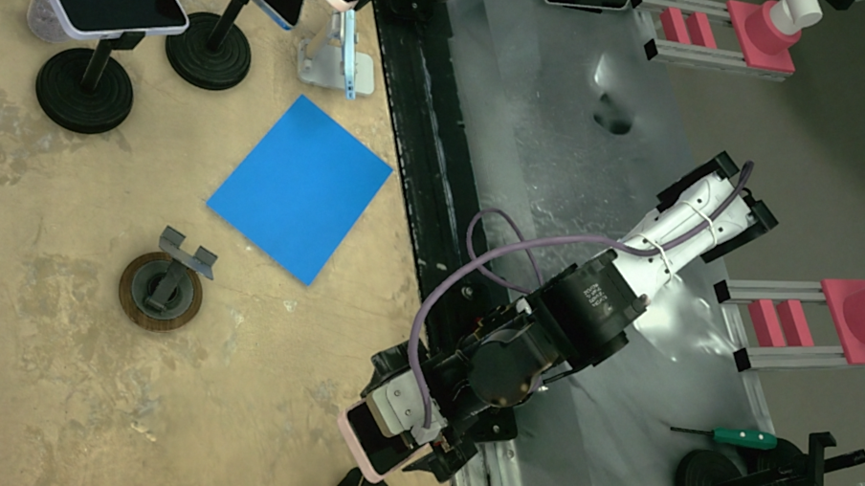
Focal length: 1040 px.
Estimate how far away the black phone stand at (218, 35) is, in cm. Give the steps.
Real span ~ 10.0 cm
Endpoints: (193, 12), (250, 64)
Apparent span = sqrt((250 - 193)**2 + (64 - 12)**2) = 77 px
Depth = focal length * real span / apparent span = 1040 * 10.0 / 77 = 135.1 cm
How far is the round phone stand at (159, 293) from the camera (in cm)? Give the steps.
Real span ~ 10.0 cm
Endpoints: (139, 326), (185, 252)
Apparent span = sqrt((185 - 139)**2 + (326 - 252)**2) = 87 px
Depth = focal length * real span / apparent span = 1040 * 10.0 / 87 = 119.5 cm
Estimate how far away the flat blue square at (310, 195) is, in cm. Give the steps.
Real span ~ 16.1 cm
Endpoints: (253, 148), (350, 228)
Apparent span = sqrt((350 - 253)**2 + (228 - 148)**2) = 126 px
Depth = focal length * real span / apparent span = 1040 * 16.1 / 126 = 132.9 cm
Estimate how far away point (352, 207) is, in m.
1.350
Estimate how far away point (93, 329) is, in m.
1.128
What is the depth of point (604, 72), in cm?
168.1
